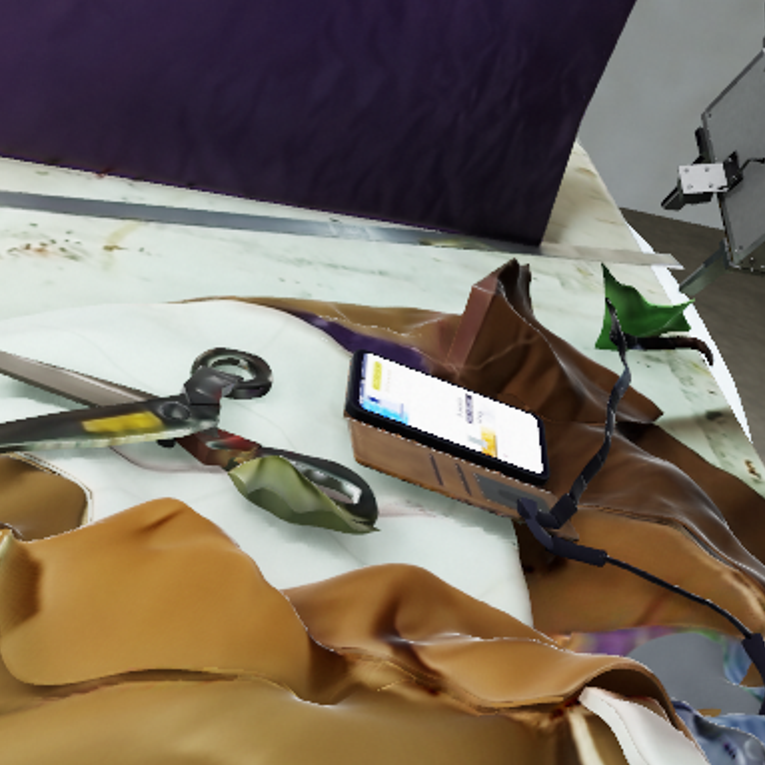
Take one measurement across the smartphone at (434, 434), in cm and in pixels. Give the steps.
Actual span ≈ 16.5 cm
Opposite edges: (345, 400), (548, 477)
Span in the image = √((548 − 345)² + (477 − 400)²) = 217 px
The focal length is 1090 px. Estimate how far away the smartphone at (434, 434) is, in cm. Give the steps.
Distance from the camera = focal length × actual span ÷ span in the image = 1090 × 16.5 ÷ 217 = 82.9 cm
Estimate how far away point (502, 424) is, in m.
0.847
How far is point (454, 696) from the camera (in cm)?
39.9
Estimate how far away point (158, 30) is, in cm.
107.3
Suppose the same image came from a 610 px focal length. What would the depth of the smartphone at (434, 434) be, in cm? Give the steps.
Distance from the camera = focal length × actual span ÷ span in the image = 610 × 16.5 ÷ 217 = 46.4 cm
